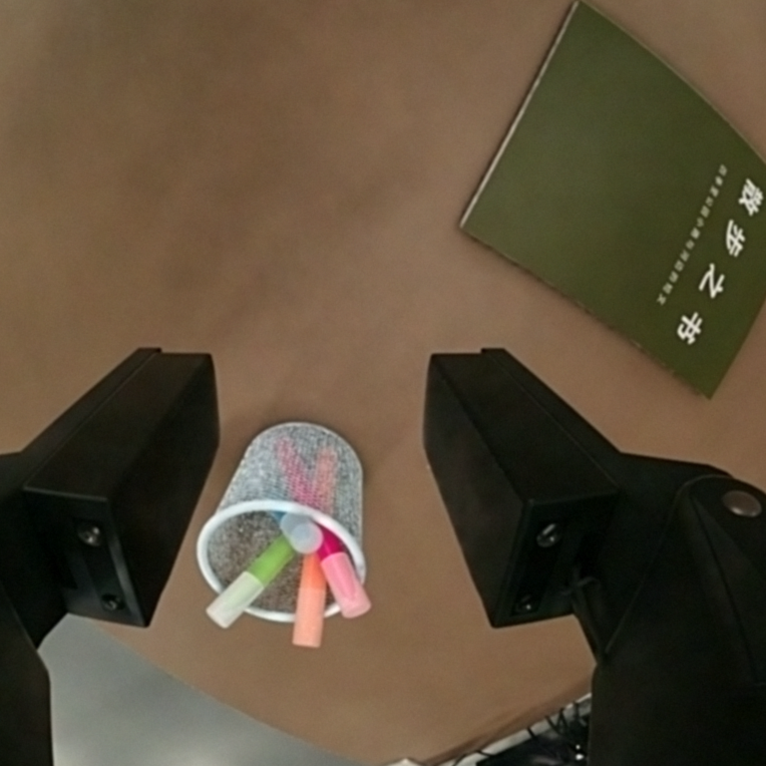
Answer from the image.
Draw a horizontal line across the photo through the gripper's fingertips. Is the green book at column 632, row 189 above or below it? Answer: In the photo, the green book at column 632, row 189 is above the gripper's fingertips.
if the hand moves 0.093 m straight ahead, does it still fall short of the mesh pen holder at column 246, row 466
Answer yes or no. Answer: Yes
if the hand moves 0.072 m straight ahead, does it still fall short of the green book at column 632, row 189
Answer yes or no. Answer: Yes
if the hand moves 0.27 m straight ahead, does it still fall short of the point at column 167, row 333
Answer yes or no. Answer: No
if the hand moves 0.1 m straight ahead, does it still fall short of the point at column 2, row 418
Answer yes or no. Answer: Yes
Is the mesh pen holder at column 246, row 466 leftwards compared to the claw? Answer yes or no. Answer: Yes
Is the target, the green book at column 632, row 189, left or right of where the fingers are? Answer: Looks like right.
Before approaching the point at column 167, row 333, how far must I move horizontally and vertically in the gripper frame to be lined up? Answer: Go 0.102 m to the left and 0.047 m down.
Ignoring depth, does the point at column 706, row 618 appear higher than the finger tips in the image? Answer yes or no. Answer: No.
